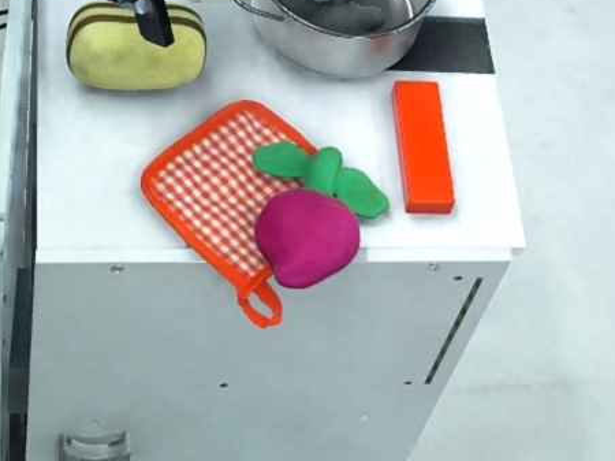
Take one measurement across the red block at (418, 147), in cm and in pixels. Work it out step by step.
Physical size ≈ 3.1 cm
Endpoints: (397, 150), (446, 144)
Size in the image = √((446 - 397)² + (150 - 144)²) = 49 px
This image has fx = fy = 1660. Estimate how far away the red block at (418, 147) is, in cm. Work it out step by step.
Distance from the camera = focal length × physical size / size in the image = 1660 × 3.1 / 49 = 105.0 cm
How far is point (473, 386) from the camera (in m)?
1.872
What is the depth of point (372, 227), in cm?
101.4
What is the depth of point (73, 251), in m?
0.977
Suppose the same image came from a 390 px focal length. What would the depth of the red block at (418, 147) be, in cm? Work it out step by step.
Distance from the camera = focal length × physical size / size in the image = 390 × 3.1 / 49 = 24.7 cm
